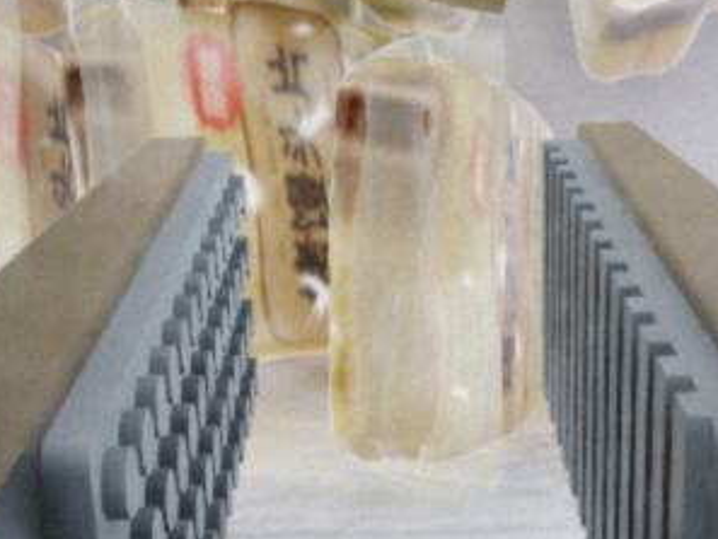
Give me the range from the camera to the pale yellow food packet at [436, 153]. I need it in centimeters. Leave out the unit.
16.4
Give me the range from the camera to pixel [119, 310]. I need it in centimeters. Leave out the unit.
7.0
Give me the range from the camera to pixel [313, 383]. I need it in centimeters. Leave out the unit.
23.6
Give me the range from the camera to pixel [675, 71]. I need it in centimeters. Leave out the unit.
23.3
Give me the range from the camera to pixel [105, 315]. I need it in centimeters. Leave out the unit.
6.7
